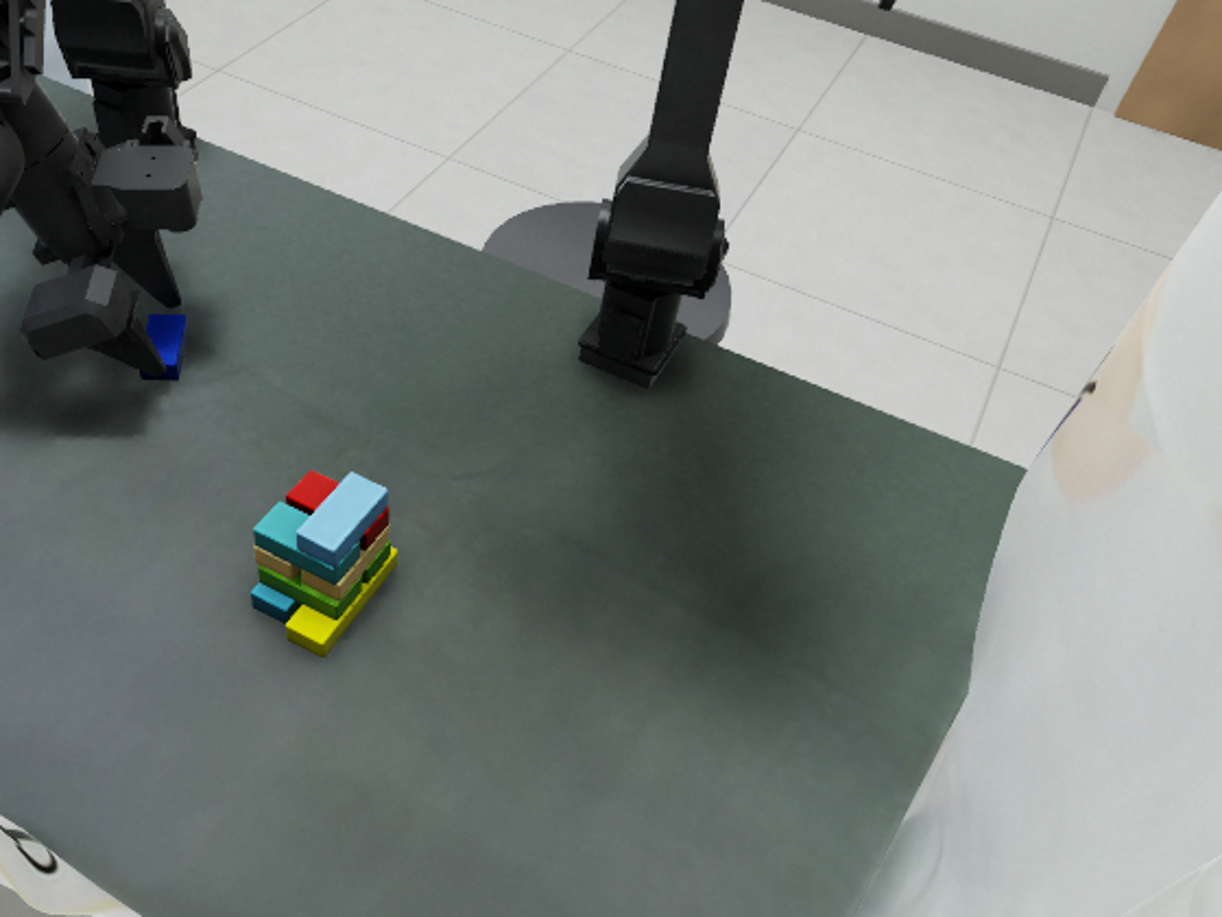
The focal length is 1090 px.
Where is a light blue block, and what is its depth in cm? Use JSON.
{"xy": [339, 527], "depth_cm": 60.2}
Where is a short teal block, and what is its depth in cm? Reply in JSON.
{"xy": [284, 533], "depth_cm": 61.6}
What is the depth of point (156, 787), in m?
0.583
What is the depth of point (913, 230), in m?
2.339
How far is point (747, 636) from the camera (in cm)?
68.3
